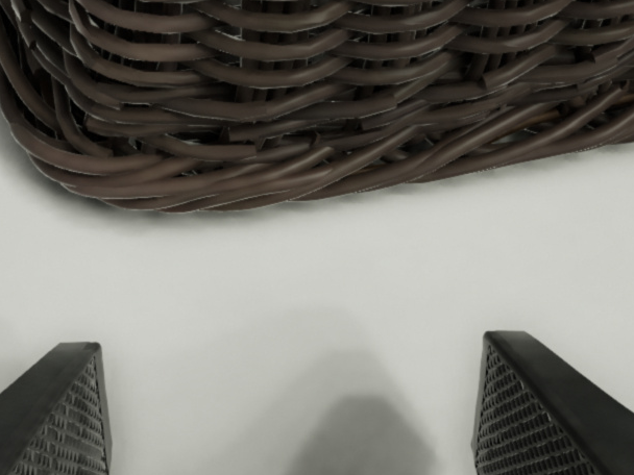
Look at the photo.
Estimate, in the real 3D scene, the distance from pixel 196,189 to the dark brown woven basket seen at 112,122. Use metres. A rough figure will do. 0.02 m
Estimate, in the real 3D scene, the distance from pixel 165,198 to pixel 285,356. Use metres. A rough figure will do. 0.03 m
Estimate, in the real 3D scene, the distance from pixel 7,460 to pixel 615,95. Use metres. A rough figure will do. 0.12 m
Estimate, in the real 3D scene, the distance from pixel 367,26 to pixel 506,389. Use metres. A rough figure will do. 0.06 m
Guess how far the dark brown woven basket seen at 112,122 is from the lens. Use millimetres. 140 mm
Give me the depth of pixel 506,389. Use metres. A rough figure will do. 0.11 m
